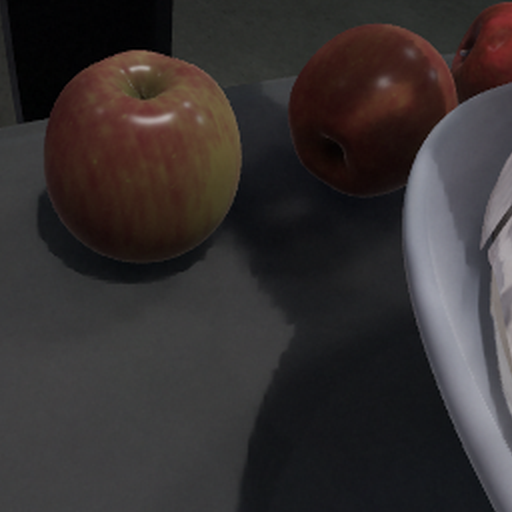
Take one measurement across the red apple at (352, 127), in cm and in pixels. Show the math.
True size: about 7.8 cm
Edges: (319, 179), (415, 34)
Apparent size = sqrt((415 - 319)^2 + (179 - 34)^2) = 174 px
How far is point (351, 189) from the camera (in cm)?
26.3
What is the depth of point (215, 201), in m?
0.224
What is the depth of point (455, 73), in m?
0.319
